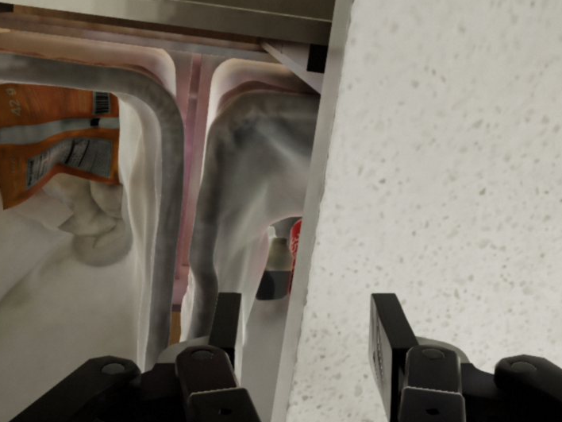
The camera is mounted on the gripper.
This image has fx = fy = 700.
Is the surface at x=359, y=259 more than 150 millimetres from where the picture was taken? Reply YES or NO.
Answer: YES
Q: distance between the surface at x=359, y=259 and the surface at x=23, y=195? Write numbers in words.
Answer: five hundred sixty-one millimetres
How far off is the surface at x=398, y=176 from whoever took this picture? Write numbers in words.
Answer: three hundred eleven millimetres
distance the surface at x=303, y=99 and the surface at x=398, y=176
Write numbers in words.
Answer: two hundred ten millimetres
